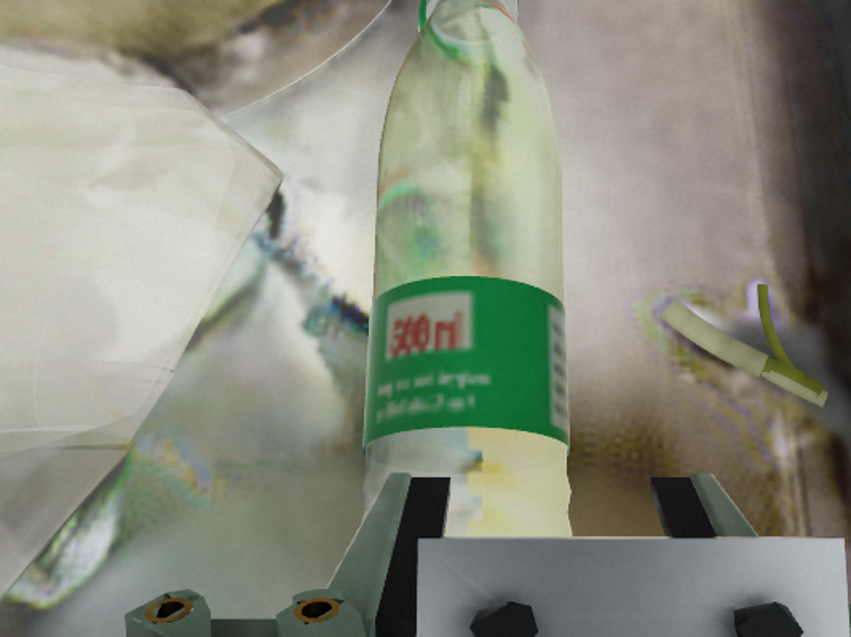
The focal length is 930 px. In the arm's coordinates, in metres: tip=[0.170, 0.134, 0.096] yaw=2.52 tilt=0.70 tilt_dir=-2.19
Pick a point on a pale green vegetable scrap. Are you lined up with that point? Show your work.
Pale green vegetable scrap: at (728, 350)
Spot straight below the gripper: (540, 586)
Error right in the image ≈ 0.068 m
Error up in the image ≈ 0.088 m
Image right, in the arm's axes = (cos(yaw), sin(yaw)) = (cos(2.52), sin(2.52)) = (-0.813, 0.582)
Image up, in the arm's axes = (-sin(yaw), cos(yaw)) = (-0.582, -0.813)
Move = error right * image right + error up * image up = 0.068 * (-0.813, 0.582) + 0.088 * (-0.582, -0.813) = (-0.106, -0.032) m
Goal = tip + move = (0.170, 0.134) + (-0.106, -0.032) = (0.064, 0.102) m
Length of the move = sqrt((-0.106)^2 + (-0.032)^2) = 0.111 m
Lined up (within 0.02 m)? 0.111 >= 0.02, so no
